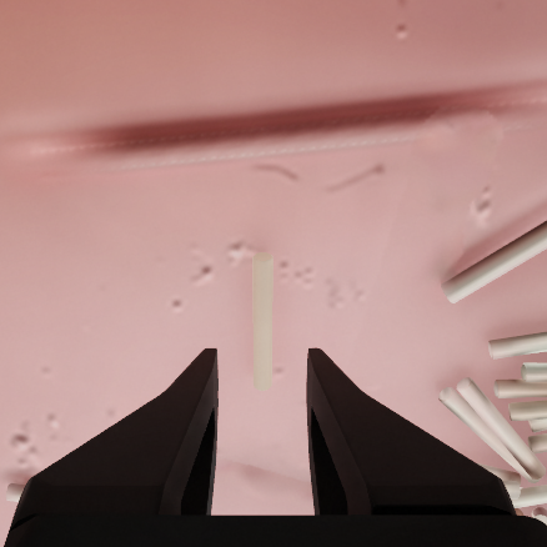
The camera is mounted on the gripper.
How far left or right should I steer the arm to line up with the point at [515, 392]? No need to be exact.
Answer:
0.07 m right
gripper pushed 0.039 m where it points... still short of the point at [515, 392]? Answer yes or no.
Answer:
No
